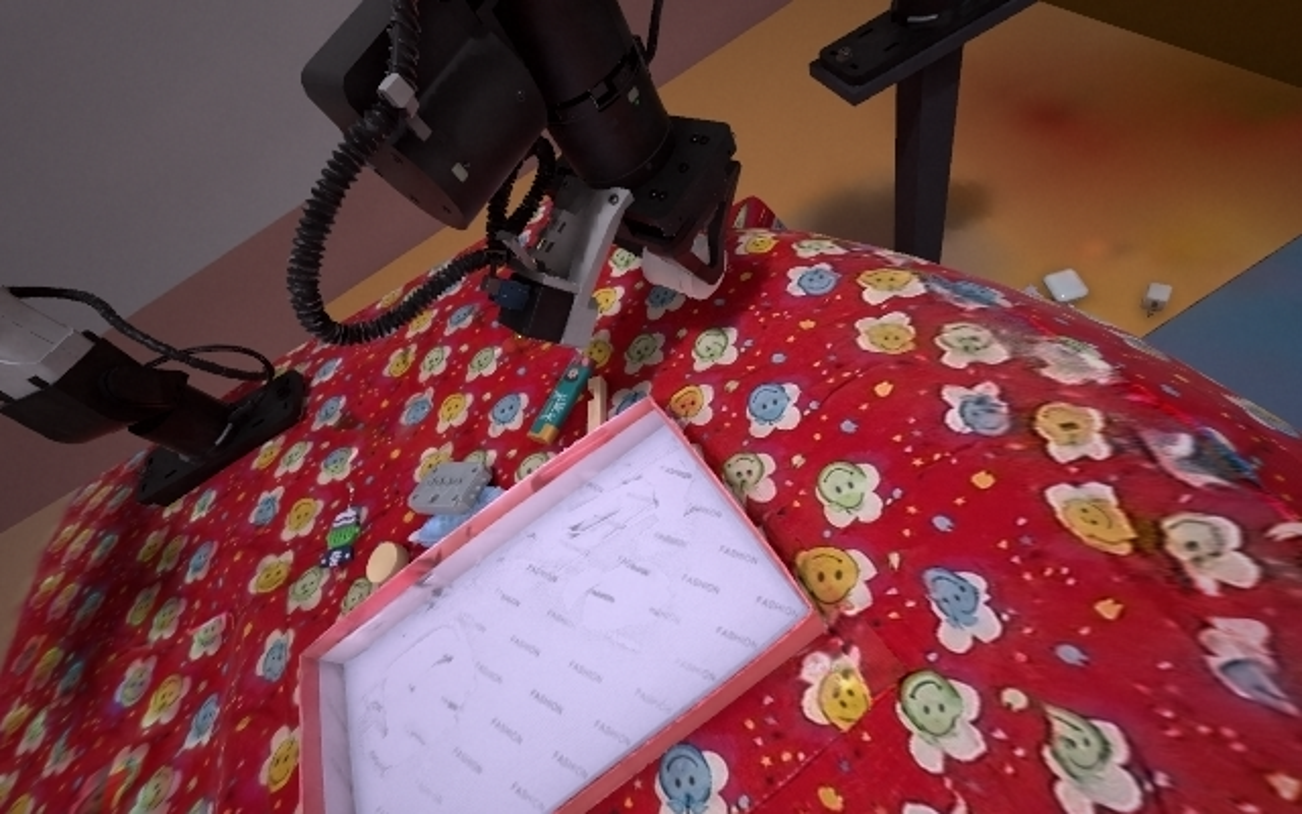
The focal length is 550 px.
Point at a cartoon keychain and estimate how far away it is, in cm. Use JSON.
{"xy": [340, 540], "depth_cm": 44.5}
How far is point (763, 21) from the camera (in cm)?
145.7
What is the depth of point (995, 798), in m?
0.238
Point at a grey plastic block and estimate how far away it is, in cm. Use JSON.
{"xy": [460, 481], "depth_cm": 40.8}
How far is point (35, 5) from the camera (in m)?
1.267
